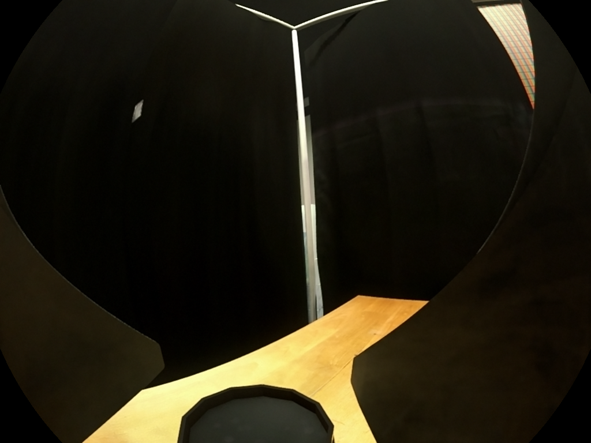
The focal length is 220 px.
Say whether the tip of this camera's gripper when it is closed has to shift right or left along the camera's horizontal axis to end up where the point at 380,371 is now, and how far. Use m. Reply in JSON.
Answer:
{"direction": "right", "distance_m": 0.037}

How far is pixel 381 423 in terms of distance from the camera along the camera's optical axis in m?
0.035

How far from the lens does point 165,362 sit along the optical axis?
44.8 centimetres

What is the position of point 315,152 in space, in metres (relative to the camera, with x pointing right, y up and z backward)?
(0.090, 0.303, -0.940)

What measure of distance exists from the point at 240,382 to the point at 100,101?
0.611 meters

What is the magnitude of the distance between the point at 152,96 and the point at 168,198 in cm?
31.2

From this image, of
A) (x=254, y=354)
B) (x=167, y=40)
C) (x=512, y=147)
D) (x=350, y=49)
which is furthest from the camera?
(x=350, y=49)

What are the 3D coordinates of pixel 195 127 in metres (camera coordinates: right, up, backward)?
(-0.285, 0.270, -0.552)

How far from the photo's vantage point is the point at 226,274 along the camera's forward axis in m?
0.601

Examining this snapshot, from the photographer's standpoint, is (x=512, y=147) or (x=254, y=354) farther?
(x=512, y=147)

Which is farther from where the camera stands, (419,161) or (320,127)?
(320,127)

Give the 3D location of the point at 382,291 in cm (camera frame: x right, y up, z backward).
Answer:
(27.1, -21.7, -62.8)

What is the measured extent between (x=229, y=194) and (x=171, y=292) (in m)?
0.321

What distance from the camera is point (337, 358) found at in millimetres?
306

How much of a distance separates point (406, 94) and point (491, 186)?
410 millimetres

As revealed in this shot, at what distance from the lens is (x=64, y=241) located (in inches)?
10.42

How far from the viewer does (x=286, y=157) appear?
783 millimetres

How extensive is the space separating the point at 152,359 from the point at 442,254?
0.698 metres

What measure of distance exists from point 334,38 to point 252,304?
1222mm

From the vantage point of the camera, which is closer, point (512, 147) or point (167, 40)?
point (512, 147)

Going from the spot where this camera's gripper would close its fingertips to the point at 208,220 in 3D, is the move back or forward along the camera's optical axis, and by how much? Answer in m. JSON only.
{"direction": "forward", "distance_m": 0.510}

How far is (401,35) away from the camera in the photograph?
57.9cm

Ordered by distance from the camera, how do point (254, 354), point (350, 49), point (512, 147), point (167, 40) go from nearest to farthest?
point (254, 354)
point (512, 147)
point (167, 40)
point (350, 49)

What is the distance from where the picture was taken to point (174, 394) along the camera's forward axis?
0.639 ft

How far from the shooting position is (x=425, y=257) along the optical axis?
58.0cm

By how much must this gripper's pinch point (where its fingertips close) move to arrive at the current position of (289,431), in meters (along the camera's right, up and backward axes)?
(0.014, -0.032, 0.004)

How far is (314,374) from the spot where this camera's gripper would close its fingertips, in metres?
0.266
